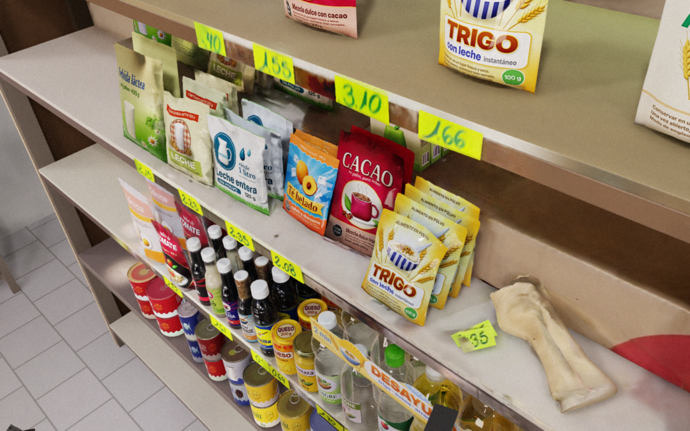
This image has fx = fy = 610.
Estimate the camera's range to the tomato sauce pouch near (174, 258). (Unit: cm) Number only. 129.2
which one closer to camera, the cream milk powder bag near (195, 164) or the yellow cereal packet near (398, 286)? yellow cereal packet
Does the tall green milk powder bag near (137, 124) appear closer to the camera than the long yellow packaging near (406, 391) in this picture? No.
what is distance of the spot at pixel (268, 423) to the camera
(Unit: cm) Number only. 143.9
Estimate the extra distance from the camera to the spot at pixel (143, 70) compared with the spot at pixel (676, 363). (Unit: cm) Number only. 41.6
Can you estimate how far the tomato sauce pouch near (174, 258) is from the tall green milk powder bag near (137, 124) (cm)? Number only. 30.7
